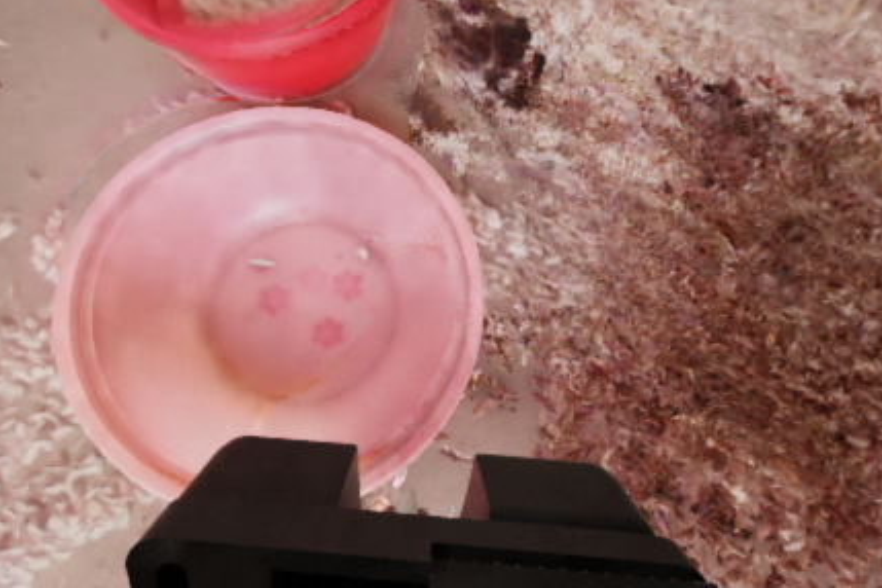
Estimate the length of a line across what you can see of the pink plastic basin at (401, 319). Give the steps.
Real size ≈ 36.6 cm
Edge pixels: (53, 307), (485, 298)
Apparent size = sqrt((485 - 53)^2 + (307 - 298)^2) = 432 px
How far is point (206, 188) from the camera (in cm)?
35.4
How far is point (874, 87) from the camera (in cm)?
44.8
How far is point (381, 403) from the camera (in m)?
0.332
